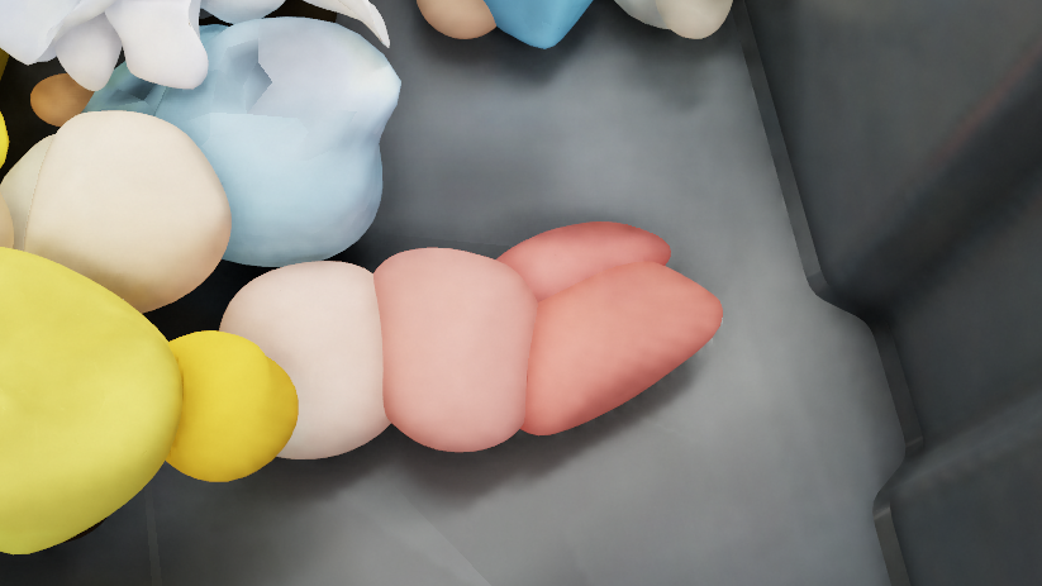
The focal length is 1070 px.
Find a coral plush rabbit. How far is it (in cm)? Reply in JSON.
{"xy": [514, 311], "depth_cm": 14.2}
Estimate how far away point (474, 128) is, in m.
0.18
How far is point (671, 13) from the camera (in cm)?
17.0
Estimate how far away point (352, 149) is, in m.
0.14
